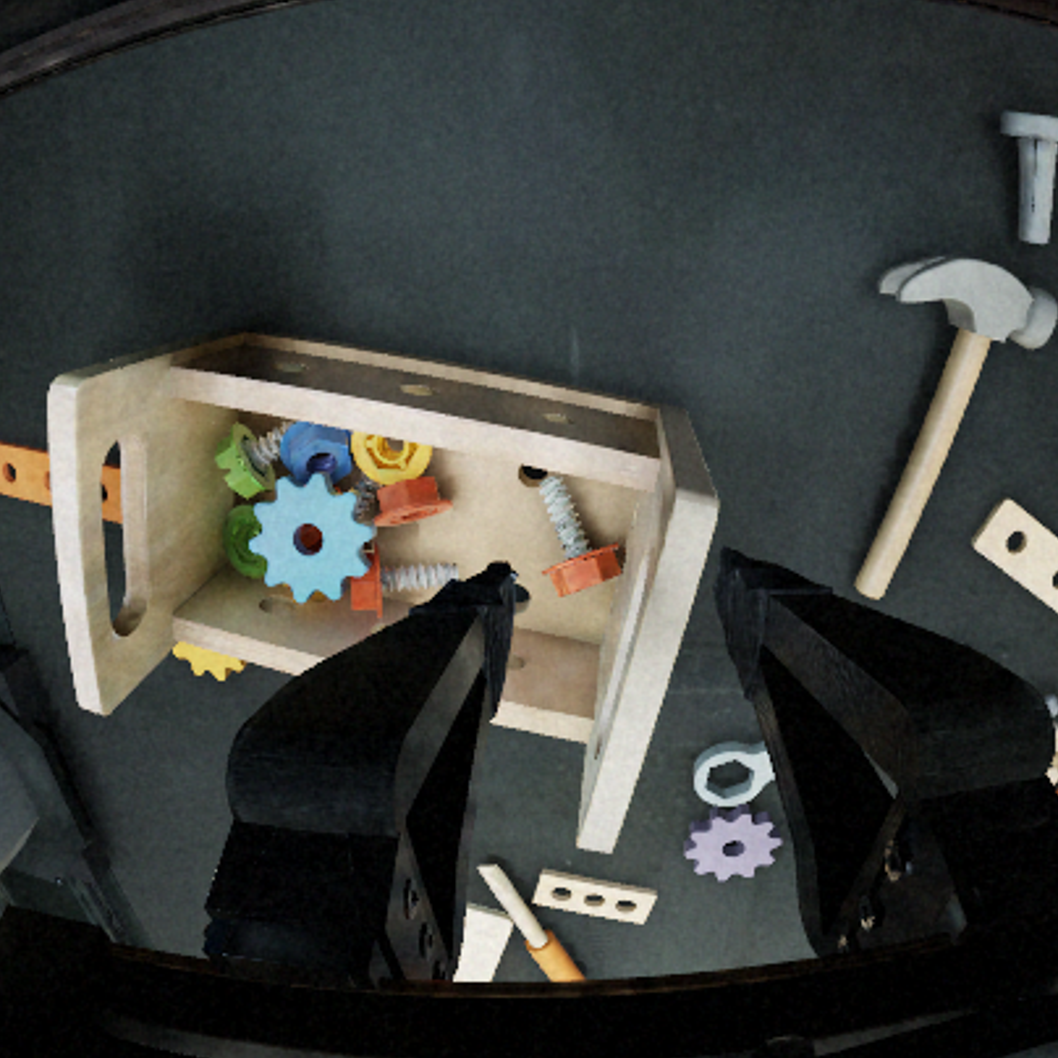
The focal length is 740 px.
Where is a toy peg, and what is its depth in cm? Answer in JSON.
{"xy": [1043, 171], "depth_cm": 23.3}
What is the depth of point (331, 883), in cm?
6.7
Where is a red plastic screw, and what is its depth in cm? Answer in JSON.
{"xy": [574, 546], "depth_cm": 29.6}
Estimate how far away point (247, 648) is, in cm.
27.9
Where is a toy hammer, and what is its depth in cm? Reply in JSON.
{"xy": [978, 320], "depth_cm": 25.3}
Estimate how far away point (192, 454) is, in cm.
26.9
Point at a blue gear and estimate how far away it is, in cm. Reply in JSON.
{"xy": [344, 525], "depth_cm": 28.4}
